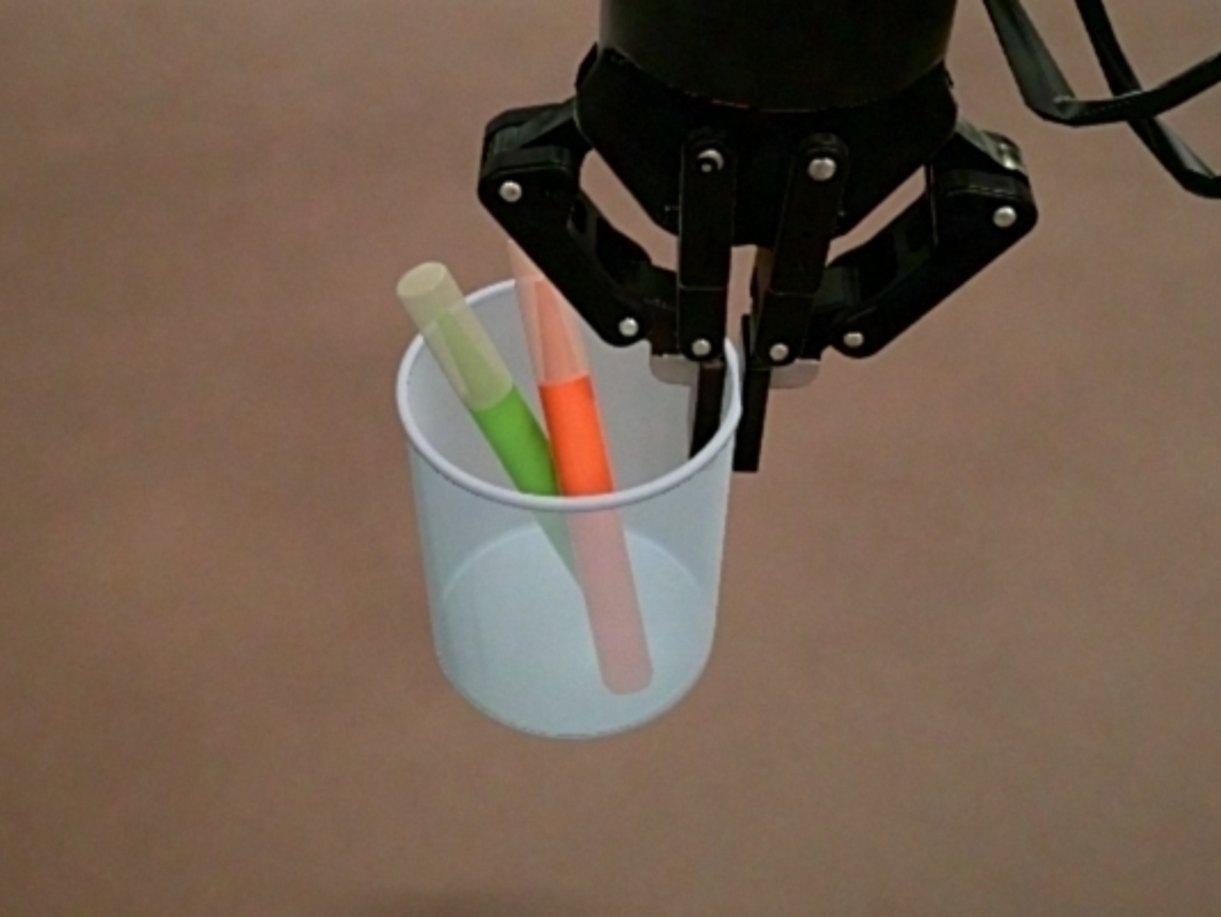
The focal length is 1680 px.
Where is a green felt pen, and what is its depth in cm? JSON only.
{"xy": [529, 472], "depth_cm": 46.0}
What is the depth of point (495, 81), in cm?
90.9
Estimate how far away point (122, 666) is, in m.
0.618
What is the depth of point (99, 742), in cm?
59.4
